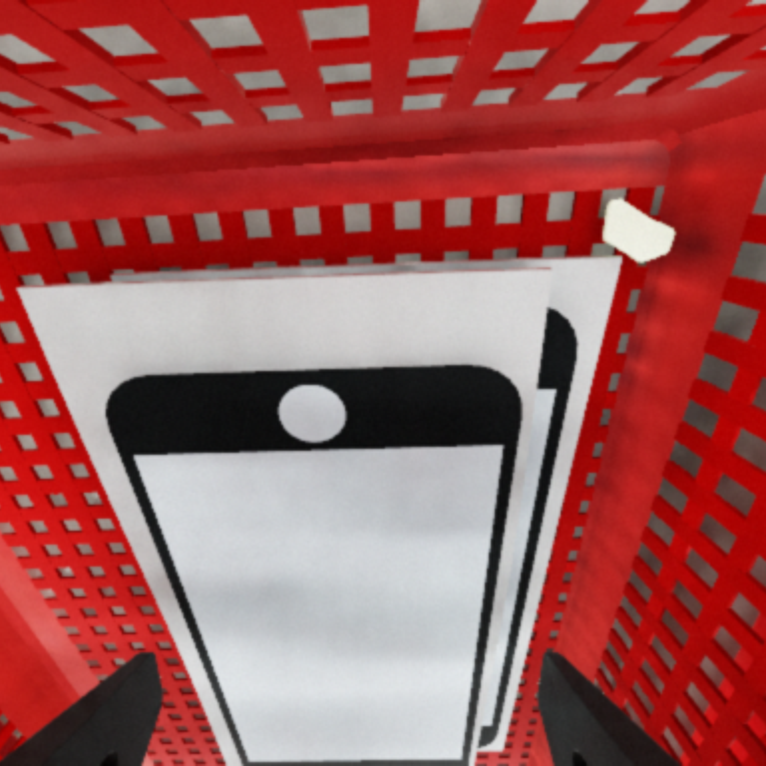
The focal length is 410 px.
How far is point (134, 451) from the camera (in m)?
0.073
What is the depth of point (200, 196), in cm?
6.4
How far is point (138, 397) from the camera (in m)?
0.068
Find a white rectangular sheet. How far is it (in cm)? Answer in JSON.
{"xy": [222, 338], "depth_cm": 6.5}
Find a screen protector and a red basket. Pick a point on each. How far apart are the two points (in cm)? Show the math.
Screen protector: at (362, 637), depth ~ 9.7 cm
Red basket: at (521, 138), depth ~ 6.0 cm
Offset across the image ~ 10.0 cm
Depth offset = 9.7 - 6.0 = 3.7 cm
Distance = sqrt(offset across the image**2 + depth offset**2) = sqrt(10.0**2 + 3.7**2) = 10.7 cm
